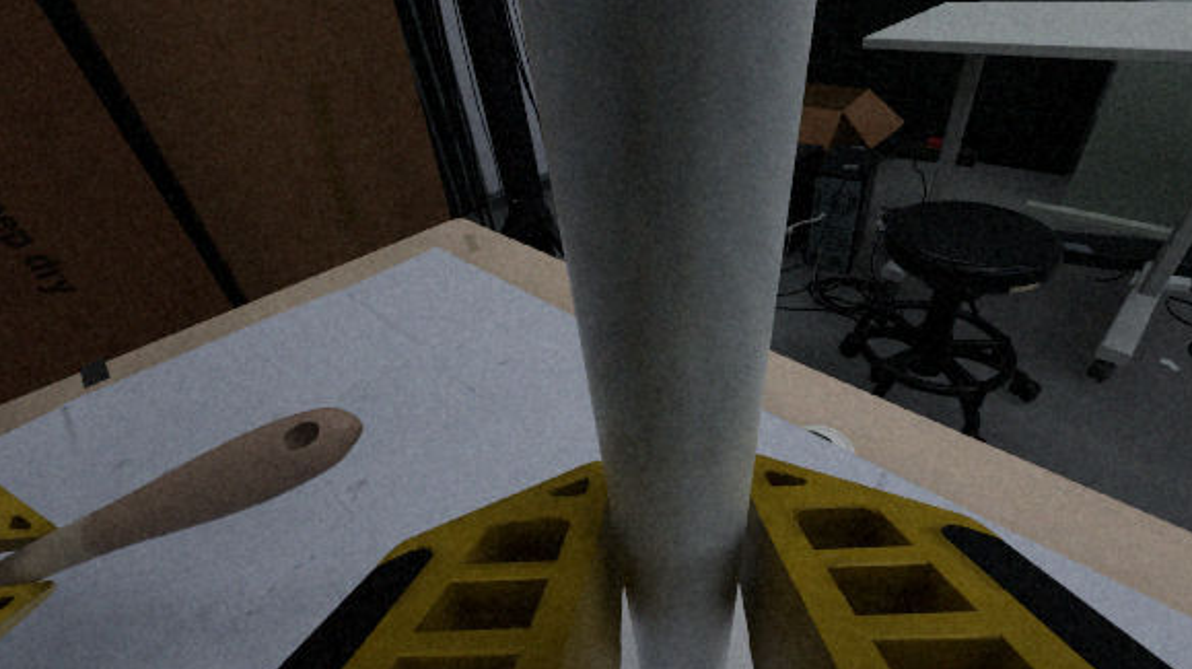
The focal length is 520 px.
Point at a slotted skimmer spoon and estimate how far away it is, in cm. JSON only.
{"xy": [283, 464], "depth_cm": 16.0}
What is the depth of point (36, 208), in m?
1.074
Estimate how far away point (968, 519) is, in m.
0.062
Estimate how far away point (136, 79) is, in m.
1.219
